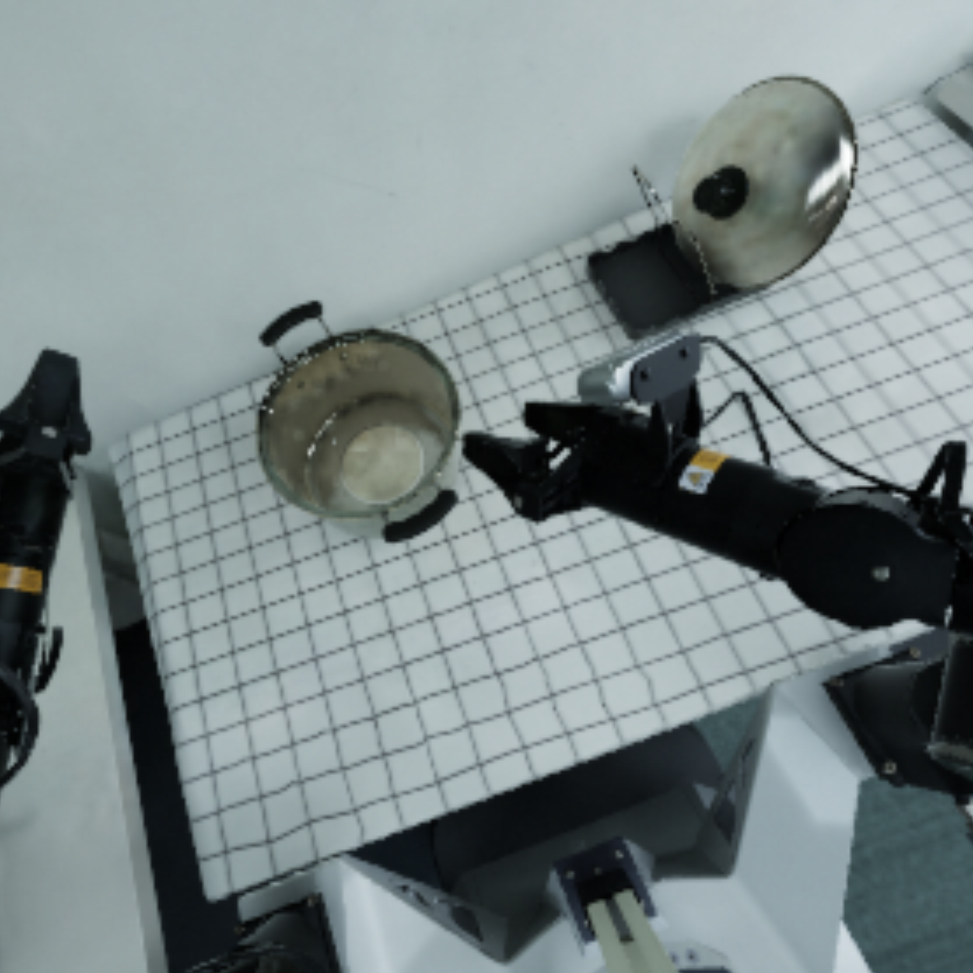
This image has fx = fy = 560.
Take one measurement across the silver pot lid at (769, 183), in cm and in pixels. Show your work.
Actual span ≈ 19.0 cm
Edges: (696, 134), (835, 227)
Span in the image = sqrt((835 - 696)^2 + (227 - 134)^2) = 167 px
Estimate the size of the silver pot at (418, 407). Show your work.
Actual span ≈ 23.4 cm
Edges: (353, 535), (362, 329)
Span in the image = sqrt((362 - 353)^2 + (535 - 329)^2) = 206 px
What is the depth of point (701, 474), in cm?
31.2
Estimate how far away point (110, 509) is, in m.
0.96
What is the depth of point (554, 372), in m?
0.72
